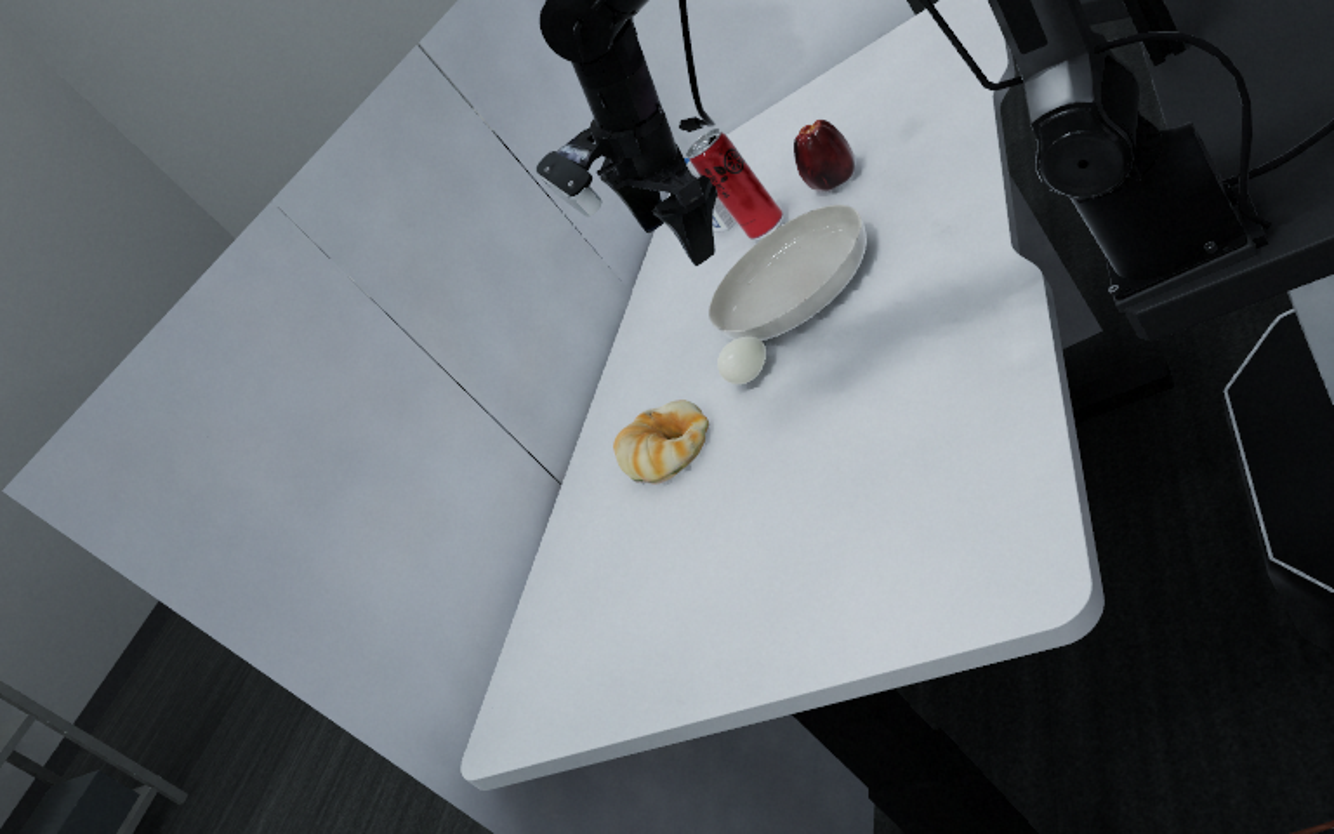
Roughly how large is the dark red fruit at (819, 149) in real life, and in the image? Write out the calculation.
Physical size ≈ 8.6 cm
Edge pixels: (807, 125), (837, 185)
Size in pixels = √((837 - 807)² + (185 - 125)²) = 67 px
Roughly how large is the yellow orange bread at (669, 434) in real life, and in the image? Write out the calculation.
Physical size ≈ 10.7 cm
Edge pixels: (625, 473), (699, 408)
Size in pixels = √((699 - 625)² + (473 - 408)²) = 98 px
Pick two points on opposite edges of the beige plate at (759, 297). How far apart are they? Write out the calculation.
Physical size ≈ 20.8 cm
Edge pixels: (717, 329), (862, 220)
Size in pixels = √((862 - 717)² + (329 - 220)²) = 181 px
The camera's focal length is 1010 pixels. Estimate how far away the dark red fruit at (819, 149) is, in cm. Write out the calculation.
Distance from the camera = focal length · physical size / size in pixels = 1010 · 8.6 / 67 = 129.6 cm
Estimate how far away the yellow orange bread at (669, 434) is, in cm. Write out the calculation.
Distance from the camera = focal length · physical size / size in pixels = 1010 · 10.7 / 98 = 110.3 cm
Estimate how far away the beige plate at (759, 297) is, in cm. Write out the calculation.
Distance from the camera = focal length · physical size / size in pixels = 1010 · 20.8 / 181 = 116.1 cm
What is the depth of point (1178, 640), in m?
1.416
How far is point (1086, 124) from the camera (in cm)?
67.5
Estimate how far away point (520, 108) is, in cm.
145.6
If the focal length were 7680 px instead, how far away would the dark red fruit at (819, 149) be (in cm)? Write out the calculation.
Distance from the camera = focal length · physical size / size in pixels = 7680 · 8.6 / 67 = 985.8 cm
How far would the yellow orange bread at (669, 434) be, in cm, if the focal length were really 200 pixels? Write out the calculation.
Distance from the camera = focal length · physical size / size in pixels = 200 · 10.7 / 98 = 21.8 cm
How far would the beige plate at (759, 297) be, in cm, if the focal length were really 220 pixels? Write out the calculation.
Distance from the camera = focal length · physical size / size in pixels = 220 · 20.8 / 181 = 25.3 cm
